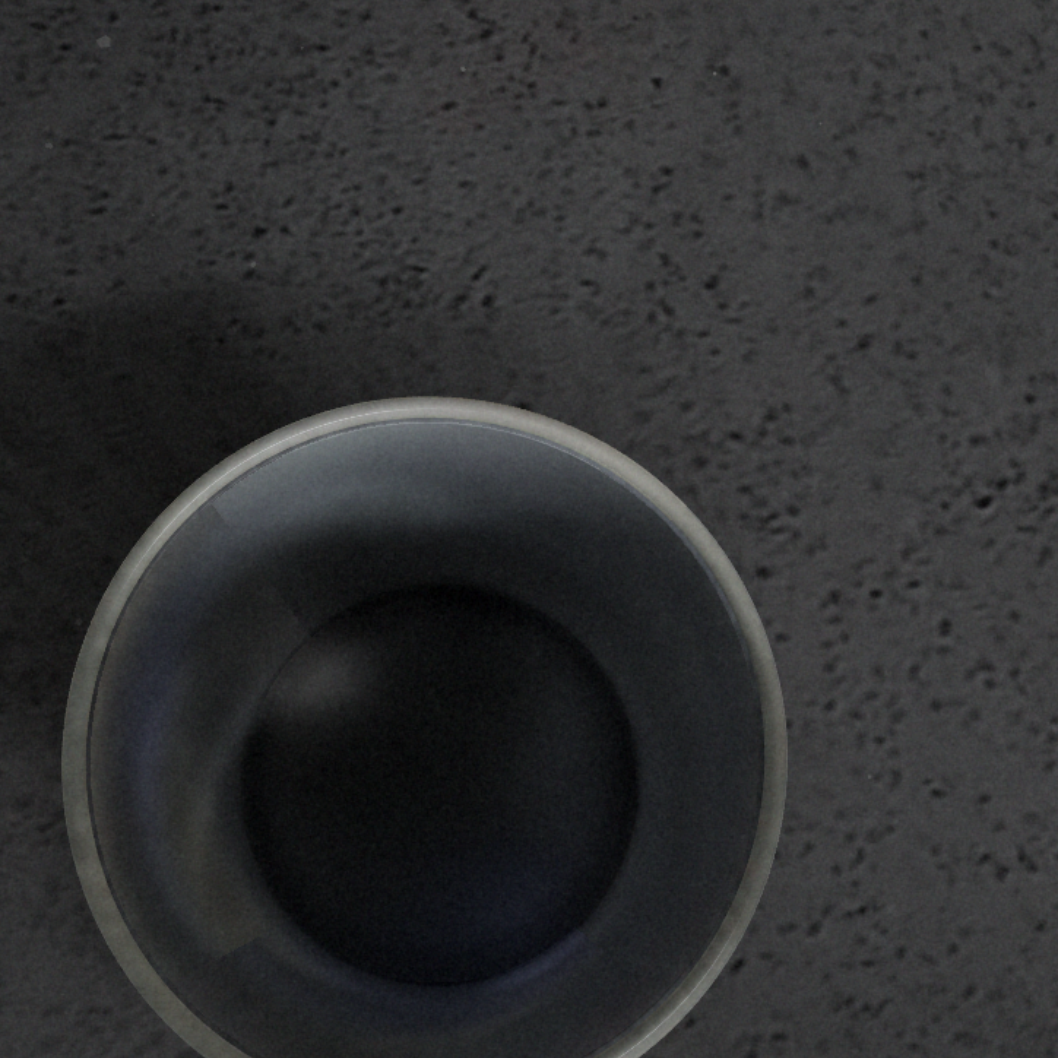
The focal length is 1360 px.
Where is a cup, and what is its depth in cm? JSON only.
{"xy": [358, 884], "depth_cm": 23.8}
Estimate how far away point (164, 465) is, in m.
0.256
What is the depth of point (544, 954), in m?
0.234
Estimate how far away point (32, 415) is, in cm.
25.7
